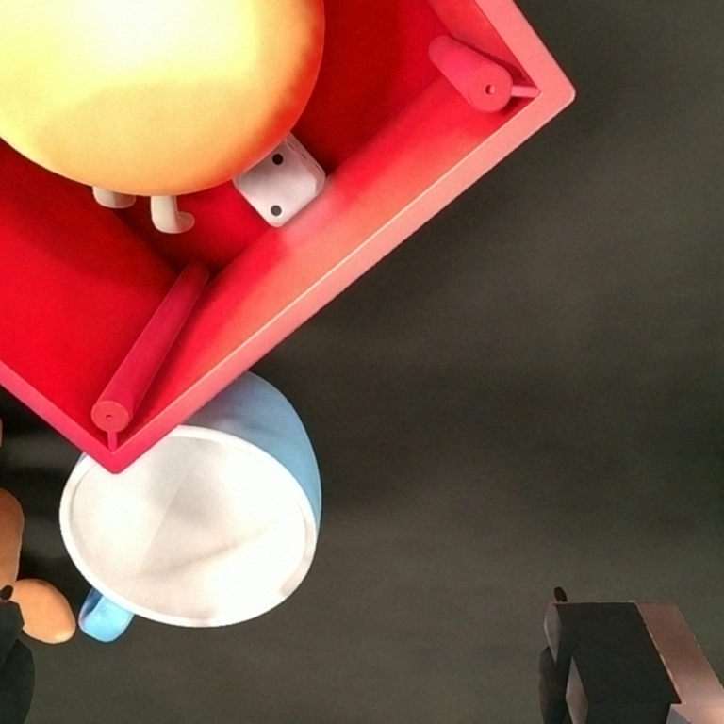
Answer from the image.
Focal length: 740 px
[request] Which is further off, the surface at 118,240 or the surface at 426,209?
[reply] the surface at 118,240
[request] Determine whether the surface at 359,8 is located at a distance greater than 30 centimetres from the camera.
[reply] no
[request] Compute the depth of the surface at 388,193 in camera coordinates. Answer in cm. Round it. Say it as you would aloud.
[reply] thirteen centimetres
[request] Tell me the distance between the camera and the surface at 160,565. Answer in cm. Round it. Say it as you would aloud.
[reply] twenty centimetres
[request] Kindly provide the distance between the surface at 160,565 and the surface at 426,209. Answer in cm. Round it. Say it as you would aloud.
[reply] thirteen centimetres
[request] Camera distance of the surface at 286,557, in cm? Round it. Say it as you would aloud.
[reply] nineteen centimetres
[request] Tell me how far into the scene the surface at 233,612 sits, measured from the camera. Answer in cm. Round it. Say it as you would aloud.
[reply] nineteen centimetres
